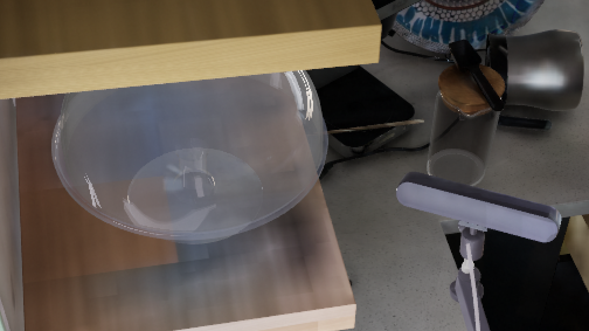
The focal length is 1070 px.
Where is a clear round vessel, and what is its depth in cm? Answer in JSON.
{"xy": [61, 166], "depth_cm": 106.6}
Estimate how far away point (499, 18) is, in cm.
221.2
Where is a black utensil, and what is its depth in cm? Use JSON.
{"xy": [461, 48], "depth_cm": 184.2}
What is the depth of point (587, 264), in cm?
202.4
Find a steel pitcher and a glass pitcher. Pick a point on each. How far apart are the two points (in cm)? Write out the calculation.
Steel pitcher: at (527, 71), depth ≈ 200.0 cm
Glass pitcher: at (469, 156), depth ≈ 187.0 cm
Gap in the image plane ≈ 20.9 cm
Depth gap = 200.0 − 187.0 = 13.0 cm
Straight-line distance = √(gap in the image plane² + depth gap²) = √(20.9² + 13.0²) = 24.6 cm
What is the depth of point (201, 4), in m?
0.811
